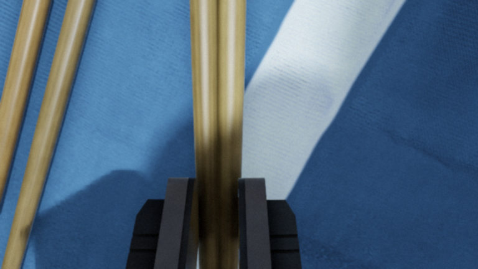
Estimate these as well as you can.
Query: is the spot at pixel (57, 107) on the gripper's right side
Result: nope
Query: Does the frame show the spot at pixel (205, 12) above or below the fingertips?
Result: above
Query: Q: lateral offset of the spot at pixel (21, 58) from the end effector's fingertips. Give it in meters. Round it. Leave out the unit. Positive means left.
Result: 0.06
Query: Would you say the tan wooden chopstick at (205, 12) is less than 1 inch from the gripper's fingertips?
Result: nope
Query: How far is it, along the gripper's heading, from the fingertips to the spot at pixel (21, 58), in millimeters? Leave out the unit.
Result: 47
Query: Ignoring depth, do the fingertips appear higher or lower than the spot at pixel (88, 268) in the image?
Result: higher
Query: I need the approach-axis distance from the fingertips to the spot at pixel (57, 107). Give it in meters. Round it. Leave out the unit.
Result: 0.04
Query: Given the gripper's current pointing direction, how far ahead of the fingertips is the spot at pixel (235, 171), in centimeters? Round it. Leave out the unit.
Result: 1
